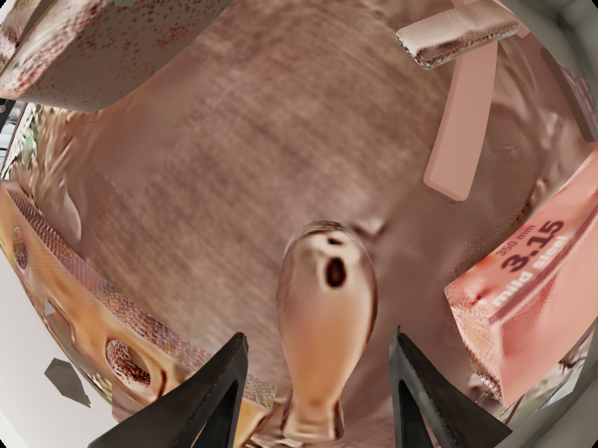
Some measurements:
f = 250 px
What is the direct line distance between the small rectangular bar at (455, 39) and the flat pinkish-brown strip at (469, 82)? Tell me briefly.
Straight line: 2.2 centimetres.
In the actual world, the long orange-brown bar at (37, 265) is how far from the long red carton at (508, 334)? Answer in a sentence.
It comes to 26.8 centimetres.
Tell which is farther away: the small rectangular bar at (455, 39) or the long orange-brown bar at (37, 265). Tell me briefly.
the long orange-brown bar
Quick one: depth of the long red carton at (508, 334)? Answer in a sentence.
Its depth is about 6.5 centimetres.
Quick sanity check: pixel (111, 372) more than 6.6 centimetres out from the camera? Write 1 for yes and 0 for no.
1
